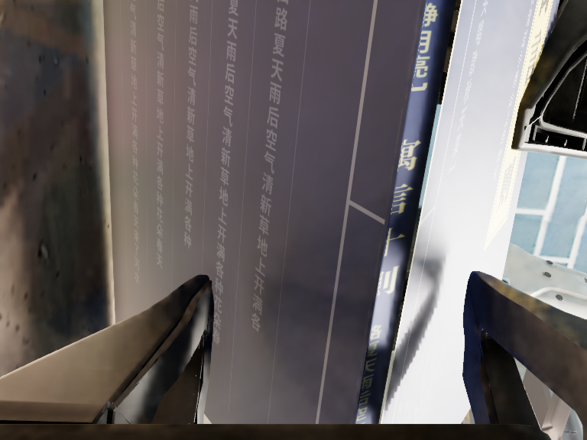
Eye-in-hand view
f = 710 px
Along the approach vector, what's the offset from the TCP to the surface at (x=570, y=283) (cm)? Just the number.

24.4

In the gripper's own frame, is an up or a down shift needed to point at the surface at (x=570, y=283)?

down

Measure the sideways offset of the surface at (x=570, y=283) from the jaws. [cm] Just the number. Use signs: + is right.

16.4

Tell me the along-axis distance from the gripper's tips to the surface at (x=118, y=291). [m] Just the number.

0.073

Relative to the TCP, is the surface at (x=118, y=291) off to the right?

No

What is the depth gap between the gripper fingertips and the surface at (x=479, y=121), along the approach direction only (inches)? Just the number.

0.4

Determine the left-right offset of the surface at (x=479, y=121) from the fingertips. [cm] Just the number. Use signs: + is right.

2.9

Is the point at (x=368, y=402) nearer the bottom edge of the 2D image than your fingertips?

Yes

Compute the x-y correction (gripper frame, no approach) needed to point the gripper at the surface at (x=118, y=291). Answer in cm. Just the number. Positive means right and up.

(-7.0, -4.5)

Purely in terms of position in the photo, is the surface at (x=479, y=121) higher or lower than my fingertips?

Higher

